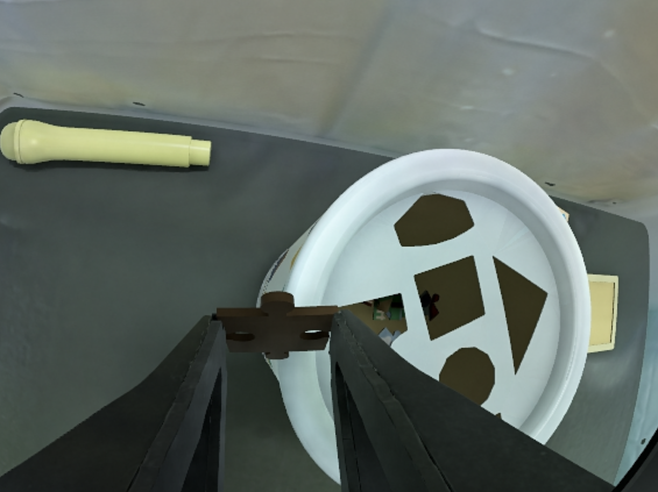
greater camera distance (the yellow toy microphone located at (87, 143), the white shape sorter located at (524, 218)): yellow toy microphone
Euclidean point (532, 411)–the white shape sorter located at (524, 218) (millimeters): 110
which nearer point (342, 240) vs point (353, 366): point (353, 366)
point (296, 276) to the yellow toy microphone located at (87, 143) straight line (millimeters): 290
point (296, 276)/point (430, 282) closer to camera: point (296, 276)
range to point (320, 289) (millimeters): 150
